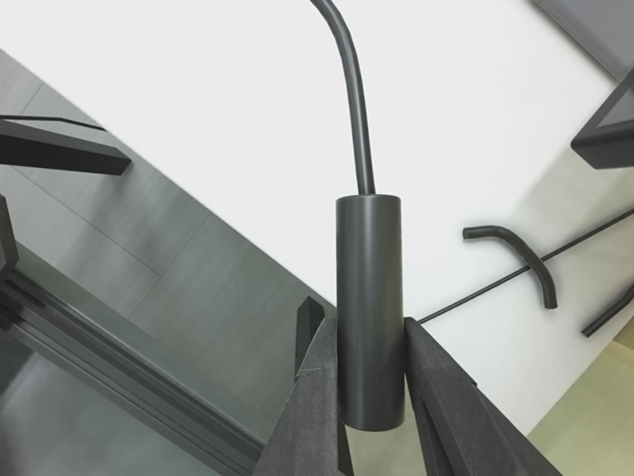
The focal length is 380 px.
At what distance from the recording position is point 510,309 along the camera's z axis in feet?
0.84

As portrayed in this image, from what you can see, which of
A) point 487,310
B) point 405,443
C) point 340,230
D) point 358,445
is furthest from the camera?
point 358,445

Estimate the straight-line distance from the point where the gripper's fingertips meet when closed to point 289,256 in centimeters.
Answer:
12.1

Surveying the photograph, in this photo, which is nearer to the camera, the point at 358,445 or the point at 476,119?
the point at 476,119

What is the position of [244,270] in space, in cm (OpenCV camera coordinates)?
(-18.9, 8.4, 98.5)

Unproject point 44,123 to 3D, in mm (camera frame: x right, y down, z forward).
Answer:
(-666, -280, 923)

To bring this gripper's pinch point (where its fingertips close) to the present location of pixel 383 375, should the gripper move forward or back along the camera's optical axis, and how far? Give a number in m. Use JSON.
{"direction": "back", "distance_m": 0.017}

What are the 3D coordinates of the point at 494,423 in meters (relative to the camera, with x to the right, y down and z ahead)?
(0.041, 0.042, 0.087)

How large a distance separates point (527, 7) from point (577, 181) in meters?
0.11

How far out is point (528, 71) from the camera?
0.781 ft

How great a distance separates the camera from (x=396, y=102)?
0.24m

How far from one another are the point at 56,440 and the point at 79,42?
0.26 m

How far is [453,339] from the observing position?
0.843 feet

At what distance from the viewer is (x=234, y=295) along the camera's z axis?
0.99 metres

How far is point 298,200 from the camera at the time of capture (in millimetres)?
242

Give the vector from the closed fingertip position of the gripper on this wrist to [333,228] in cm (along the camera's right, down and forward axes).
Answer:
(-0.7, -3.5, 11.4)

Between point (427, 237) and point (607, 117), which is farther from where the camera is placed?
point (427, 237)

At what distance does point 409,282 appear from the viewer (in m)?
0.25

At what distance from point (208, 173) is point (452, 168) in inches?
6.13

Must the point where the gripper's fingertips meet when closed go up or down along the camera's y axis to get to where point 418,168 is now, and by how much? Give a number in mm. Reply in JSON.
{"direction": "up", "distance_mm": 73}

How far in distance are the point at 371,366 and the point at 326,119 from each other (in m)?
0.17

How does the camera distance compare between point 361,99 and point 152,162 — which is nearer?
point 361,99

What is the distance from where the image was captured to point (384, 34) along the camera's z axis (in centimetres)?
23.2

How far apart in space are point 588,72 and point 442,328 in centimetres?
18.8

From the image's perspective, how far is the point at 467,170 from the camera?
0.24 meters

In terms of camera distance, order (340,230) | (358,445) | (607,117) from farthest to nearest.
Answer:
1. (358,445)
2. (607,117)
3. (340,230)

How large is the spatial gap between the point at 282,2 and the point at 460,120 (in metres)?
0.13
